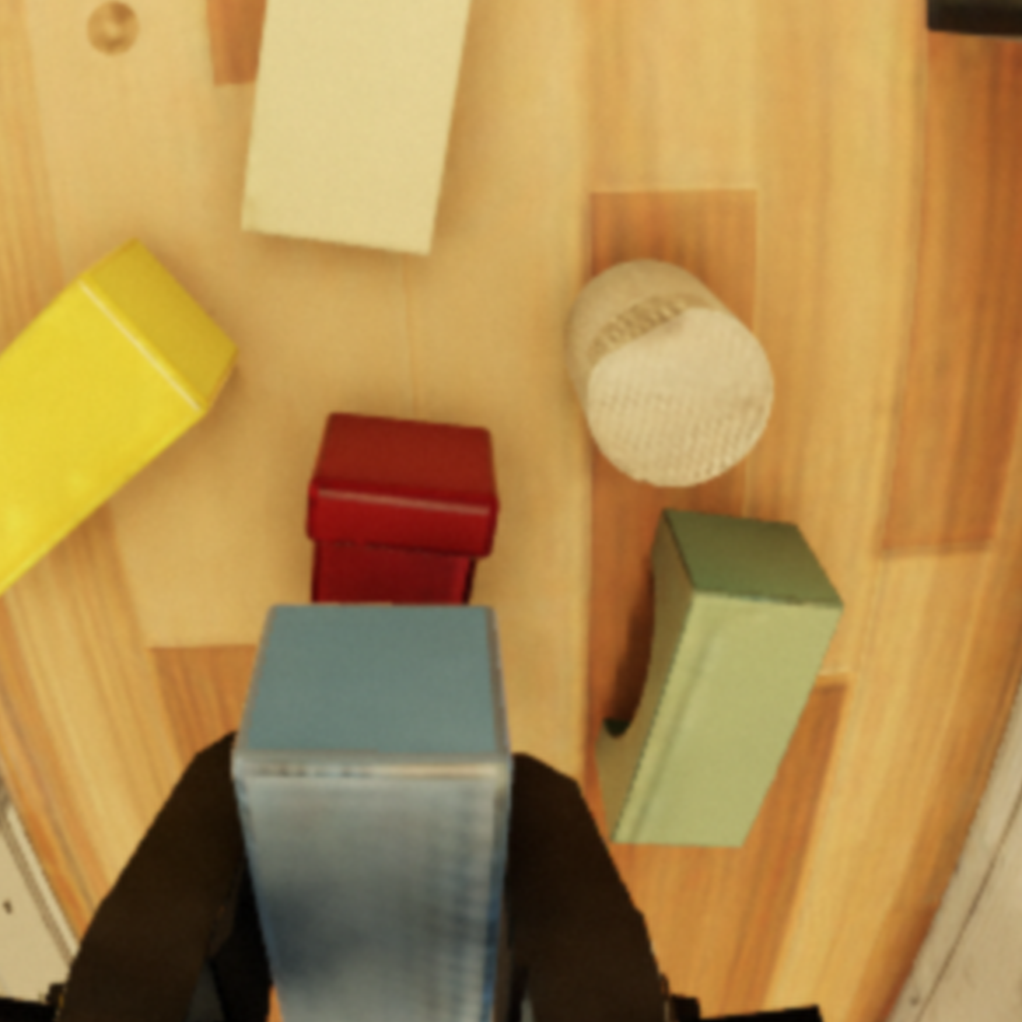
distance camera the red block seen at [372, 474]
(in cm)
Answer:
It's 15.0 centimeters away.
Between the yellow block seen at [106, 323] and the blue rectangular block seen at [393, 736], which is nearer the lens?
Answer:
The blue rectangular block sits closer.
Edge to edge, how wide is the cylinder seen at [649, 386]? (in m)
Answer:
I'd put it at 0.027 meters.
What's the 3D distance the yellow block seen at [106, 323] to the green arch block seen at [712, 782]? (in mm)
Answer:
It comes to 133 millimeters.
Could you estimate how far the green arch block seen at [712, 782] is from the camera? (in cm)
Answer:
17.3 centimeters or so.
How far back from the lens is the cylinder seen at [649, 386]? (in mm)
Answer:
It's 138 millimeters away.
